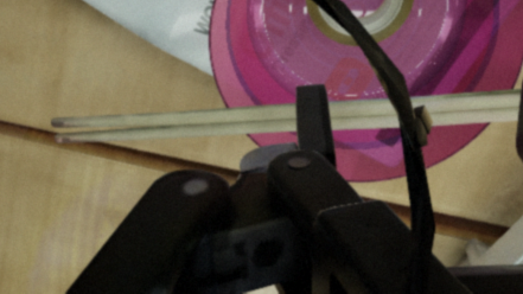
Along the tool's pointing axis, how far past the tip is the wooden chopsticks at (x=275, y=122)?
3 in.
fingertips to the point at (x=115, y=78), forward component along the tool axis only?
6 in.
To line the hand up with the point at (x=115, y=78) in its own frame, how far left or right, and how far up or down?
Left: 5 in / down: 2 in.
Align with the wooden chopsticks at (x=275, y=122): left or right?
Left.
